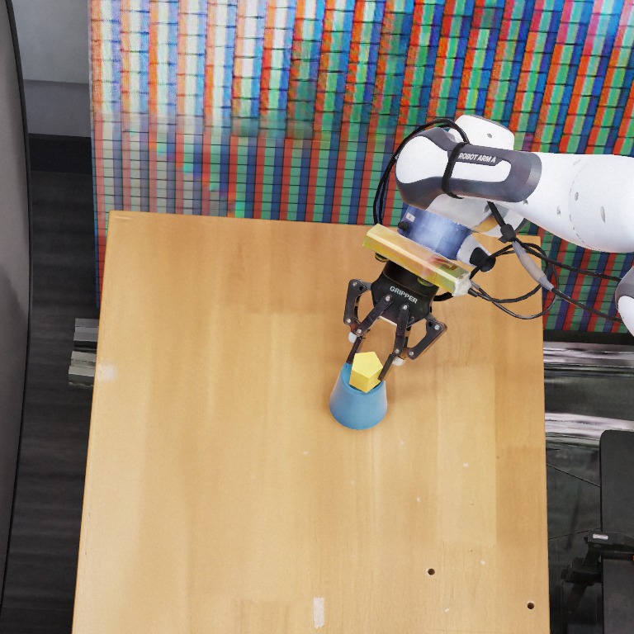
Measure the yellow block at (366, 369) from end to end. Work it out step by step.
Actual size ≈ 5.3 cm
Edge pixels: (363, 391), (370, 351)
Size in the image = √((370 - 363)² + (391 - 351)²) = 41 px
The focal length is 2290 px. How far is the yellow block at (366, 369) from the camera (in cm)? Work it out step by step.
Depth = focal length × actual size / size in the image = 2290 × 5.3 / 41 = 296.0 cm
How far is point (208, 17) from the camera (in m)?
3.153
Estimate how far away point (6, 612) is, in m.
3.645
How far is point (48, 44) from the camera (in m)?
3.740
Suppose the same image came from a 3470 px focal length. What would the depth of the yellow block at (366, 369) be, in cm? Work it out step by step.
Depth = focal length × actual size / size in the image = 3470 × 5.3 / 41 = 448.6 cm
